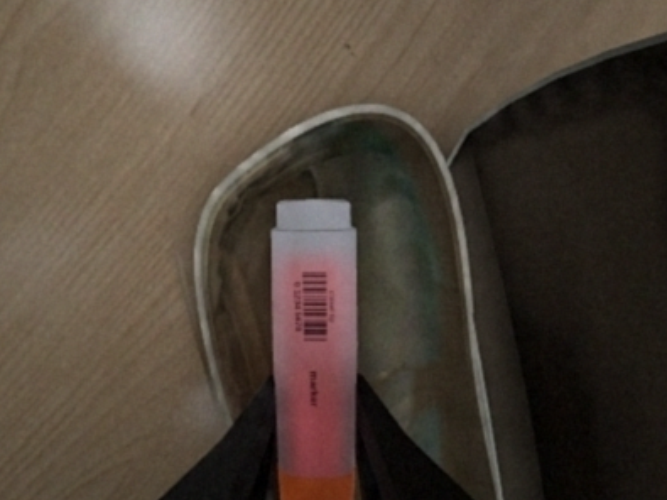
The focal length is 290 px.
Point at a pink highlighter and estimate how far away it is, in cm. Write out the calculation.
Position in the image: (299, 325)
Edge pixels: (275, 375), (355, 375)
Size in the image = 355 − 275 = 80 px
Actual size ≈ 2.4 cm
Depth = focal length × actual size ÷ size in the image = 290 × 2.4 ÷ 80 = 8.7 cm
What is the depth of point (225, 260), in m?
0.11
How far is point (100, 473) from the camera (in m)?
0.12
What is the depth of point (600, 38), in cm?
14.2
